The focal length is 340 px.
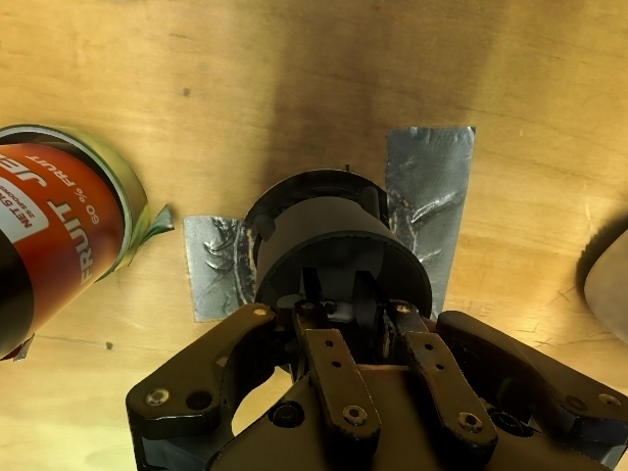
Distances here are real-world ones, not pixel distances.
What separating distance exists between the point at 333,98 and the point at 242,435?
0.536ft

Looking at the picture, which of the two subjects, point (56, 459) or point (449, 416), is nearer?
point (449, 416)

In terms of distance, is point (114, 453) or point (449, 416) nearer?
point (449, 416)

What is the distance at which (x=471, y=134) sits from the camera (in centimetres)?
19.8

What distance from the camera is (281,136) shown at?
18.6cm

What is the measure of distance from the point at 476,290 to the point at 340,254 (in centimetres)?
9.7

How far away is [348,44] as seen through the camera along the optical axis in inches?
7.00

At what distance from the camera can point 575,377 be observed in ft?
0.325

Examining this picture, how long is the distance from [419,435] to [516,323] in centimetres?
20.0

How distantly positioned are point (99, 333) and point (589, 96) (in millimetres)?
321

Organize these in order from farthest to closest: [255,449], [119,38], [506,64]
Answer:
[506,64]
[119,38]
[255,449]

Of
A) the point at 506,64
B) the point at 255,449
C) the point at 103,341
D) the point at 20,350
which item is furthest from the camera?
the point at 103,341

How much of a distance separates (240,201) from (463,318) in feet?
0.424

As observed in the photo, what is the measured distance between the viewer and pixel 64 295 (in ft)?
0.393

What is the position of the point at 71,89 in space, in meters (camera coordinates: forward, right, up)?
(0.168, -0.124, 0.072)

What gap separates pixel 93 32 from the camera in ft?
0.533

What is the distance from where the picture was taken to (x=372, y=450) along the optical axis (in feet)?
0.222

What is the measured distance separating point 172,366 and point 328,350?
0.141ft

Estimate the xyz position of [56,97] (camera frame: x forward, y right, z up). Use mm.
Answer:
(168, -133, 68)

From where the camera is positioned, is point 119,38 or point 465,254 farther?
point 465,254

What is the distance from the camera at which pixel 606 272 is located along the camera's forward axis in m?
0.210

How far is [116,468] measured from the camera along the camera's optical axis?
244mm

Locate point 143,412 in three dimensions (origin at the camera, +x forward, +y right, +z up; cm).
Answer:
(6.9, -3.9, -4.0)
